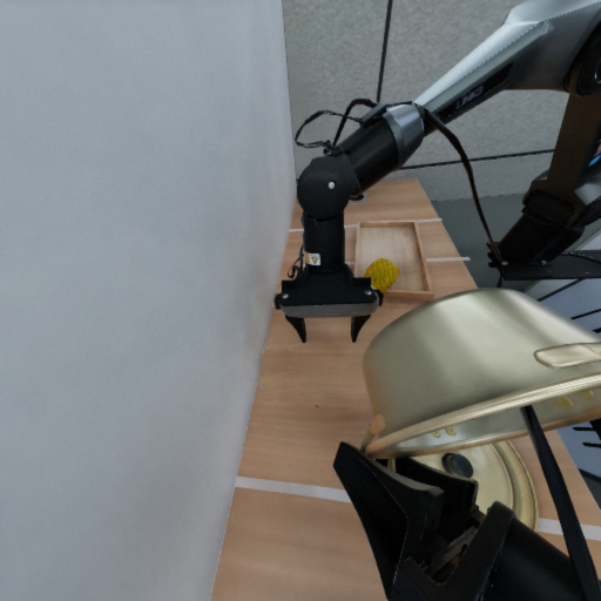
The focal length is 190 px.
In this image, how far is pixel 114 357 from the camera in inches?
4.43

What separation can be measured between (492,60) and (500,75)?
0.015 meters

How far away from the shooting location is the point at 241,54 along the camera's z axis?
0.255m

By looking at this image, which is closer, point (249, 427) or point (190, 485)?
point (190, 485)

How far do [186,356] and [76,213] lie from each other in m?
0.121

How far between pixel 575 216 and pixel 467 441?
1.383 feet

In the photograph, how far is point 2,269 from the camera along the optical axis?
7.2cm

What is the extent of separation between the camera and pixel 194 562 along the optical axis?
196 mm

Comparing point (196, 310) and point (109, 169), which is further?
point (196, 310)

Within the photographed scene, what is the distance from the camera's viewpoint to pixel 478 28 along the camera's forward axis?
18.02 inches

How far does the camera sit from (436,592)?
7.1cm

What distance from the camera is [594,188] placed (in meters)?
0.288

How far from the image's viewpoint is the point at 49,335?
0.280 ft

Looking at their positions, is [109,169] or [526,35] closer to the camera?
[109,169]

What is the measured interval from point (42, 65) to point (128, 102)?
40 millimetres

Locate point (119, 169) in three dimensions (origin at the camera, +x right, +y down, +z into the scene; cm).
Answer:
(-10.4, -7.5, 11.1)

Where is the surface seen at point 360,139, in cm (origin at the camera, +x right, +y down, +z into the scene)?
(6.0, -16.0, 19.2)
